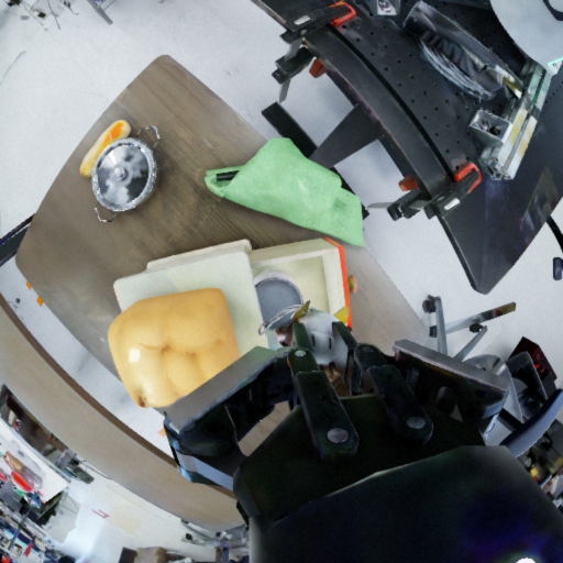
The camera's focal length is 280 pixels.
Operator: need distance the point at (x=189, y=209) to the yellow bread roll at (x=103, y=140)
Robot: That's roughly 16.7 cm.
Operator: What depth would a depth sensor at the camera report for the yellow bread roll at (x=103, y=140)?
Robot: I'd estimate 29.6 cm.
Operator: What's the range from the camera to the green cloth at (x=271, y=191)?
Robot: Estimated at 32.6 cm.
